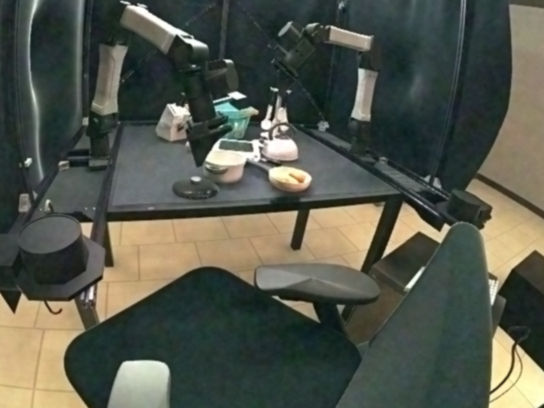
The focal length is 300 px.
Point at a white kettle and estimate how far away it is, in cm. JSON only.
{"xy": [283, 151], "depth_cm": 95.8}
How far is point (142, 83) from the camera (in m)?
1.21
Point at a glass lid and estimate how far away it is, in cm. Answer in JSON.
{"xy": [193, 193], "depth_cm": 68.2}
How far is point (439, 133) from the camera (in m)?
0.85
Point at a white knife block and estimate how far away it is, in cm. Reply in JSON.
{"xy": [170, 114], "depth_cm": 103.3}
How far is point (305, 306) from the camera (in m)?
1.35
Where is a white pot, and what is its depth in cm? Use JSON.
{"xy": [223, 169], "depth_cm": 73.7}
